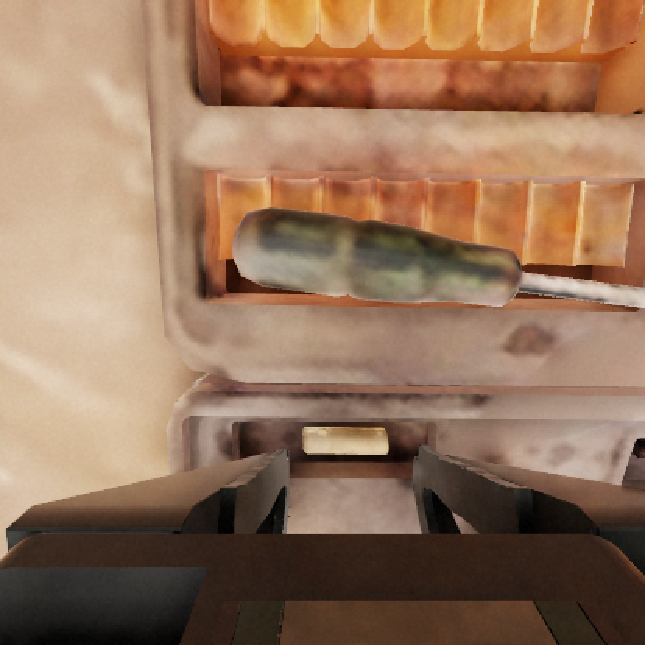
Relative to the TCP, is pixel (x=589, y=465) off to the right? Yes.
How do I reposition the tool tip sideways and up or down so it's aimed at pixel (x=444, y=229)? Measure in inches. 1 inch right and 3 inches up.
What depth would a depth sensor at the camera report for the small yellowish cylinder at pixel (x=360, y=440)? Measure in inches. About 5 inches.
